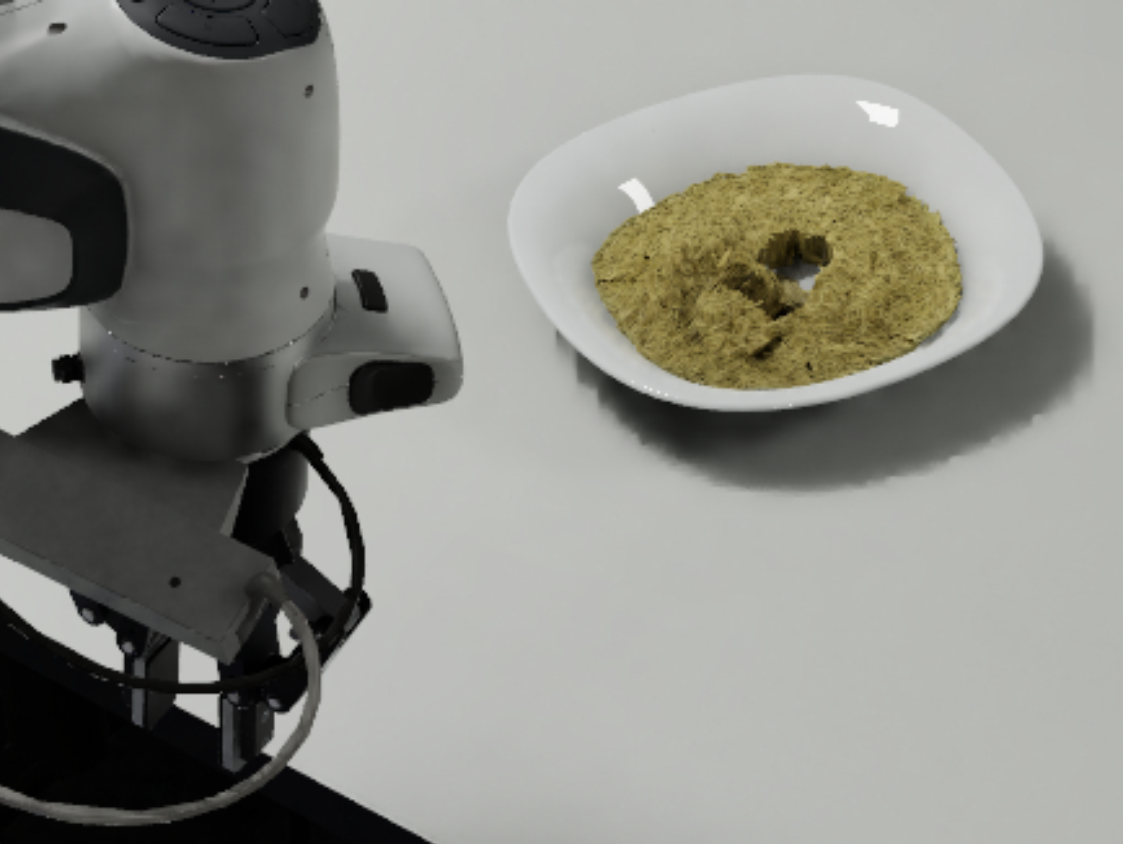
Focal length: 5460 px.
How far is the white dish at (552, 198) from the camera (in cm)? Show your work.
Actual span ~ 21.1 cm
Opposite edges: (543, 310), (1011, 176)
Apparent span = sqrt((1011 - 543)**2 + (310 - 176)**2) = 487 px
Depth = focal length * actual span / apparent span = 5460 * 21.1 / 487 = 236.6 cm
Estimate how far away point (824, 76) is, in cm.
236.4
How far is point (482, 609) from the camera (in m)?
2.192
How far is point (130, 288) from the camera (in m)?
1.833
